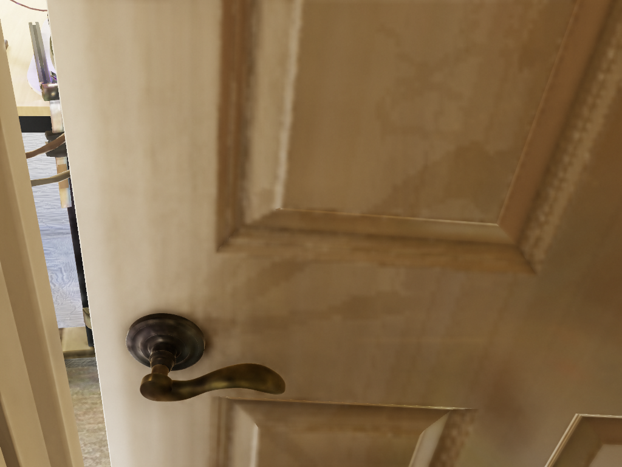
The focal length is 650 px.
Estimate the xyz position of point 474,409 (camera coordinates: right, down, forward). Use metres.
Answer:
(0.157, 0.169, 0.626)

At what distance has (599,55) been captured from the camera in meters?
0.41

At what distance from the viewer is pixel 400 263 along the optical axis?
0.51 metres

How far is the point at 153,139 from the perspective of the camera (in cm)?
43.1

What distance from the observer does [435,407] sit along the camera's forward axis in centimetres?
63.1

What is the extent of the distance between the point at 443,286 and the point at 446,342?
67 millimetres

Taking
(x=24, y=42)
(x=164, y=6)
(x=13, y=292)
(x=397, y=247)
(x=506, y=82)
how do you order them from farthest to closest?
(x=24, y=42), (x=397, y=247), (x=506, y=82), (x=164, y=6), (x=13, y=292)

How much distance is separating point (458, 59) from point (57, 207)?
6.345 feet

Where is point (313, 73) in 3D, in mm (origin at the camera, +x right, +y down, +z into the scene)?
(1, -99, 406)

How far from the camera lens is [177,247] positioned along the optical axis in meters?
0.49

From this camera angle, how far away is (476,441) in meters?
0.66

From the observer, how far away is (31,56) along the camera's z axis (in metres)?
1.26

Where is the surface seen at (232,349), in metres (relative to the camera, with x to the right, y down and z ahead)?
(-0.067, 0.100, 0.562)

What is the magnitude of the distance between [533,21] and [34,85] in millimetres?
1002

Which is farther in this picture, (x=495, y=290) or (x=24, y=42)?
(x=24, y=42)

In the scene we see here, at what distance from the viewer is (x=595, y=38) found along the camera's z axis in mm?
407

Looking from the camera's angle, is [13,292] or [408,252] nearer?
[13,292]

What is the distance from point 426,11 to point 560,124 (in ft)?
0.43

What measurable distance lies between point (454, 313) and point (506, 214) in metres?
0.10

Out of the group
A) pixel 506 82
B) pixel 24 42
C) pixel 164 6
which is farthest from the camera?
pixel 24 42

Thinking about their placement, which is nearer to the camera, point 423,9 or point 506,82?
point 423,9

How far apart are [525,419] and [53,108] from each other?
0.90m

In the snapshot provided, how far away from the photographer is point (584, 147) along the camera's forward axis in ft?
1.47
